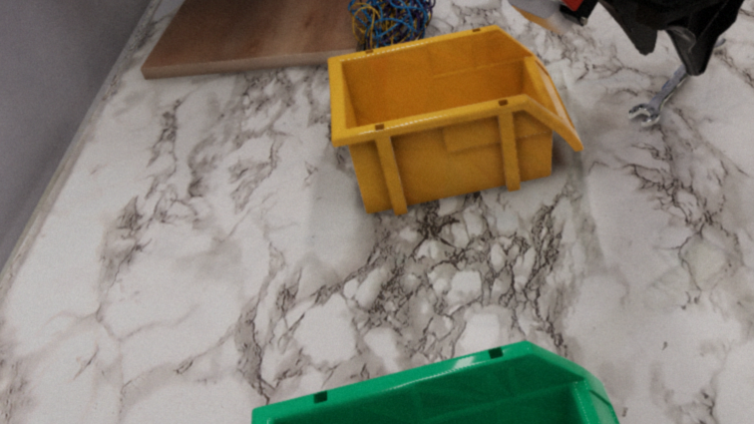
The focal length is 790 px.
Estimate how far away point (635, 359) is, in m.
0.483
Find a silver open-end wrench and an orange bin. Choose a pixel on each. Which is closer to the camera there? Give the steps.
Silver open-end wrench: pixel (673, 82), depth ≈ 69.0 cm
Orange bin: pixel (482, 120), depth ≈ 57.0 cm
Compare the depths: 57.0 < 69.0
Closer to the camera: orange bin
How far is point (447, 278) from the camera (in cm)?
55.1
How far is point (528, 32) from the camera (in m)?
0.793
